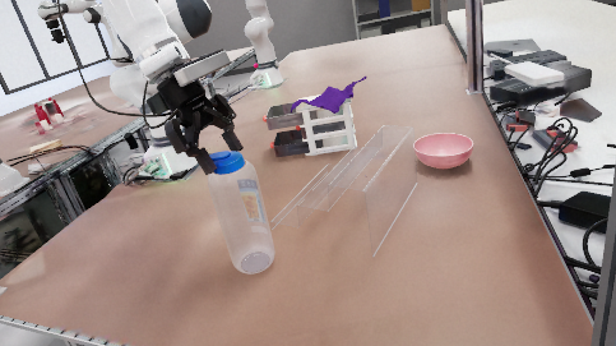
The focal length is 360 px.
Identify the one closer to the camera: the clear storage rack at column 379, row 183 or the white small drawer cabinet at column 332, row 133. Answer: The clear storage rack.
How far away does the purple towel at column 334, row 96 sit from the point where this was shot? (in cm) A rough figure will do. Answer: 110 cm.
Which is closer: the pink bowl at column 444, row 147, the point at column 543, row 74? Answer: The pink bowl at column 444, row 147.
quick check: the point at column 107, row 218 or the translucent bottle at column 251, row 218 closer to cam? Answer: The translucent bottle at column 251, row 218.
How far from the camera would you say the point at column 413, row 247 is? (in cm) A rough figure will do. Answer: 75 cm.
What's the camera's distance to the point at column 338, row 70? (in cm) A rough figure will do. Answer: 212 cm.
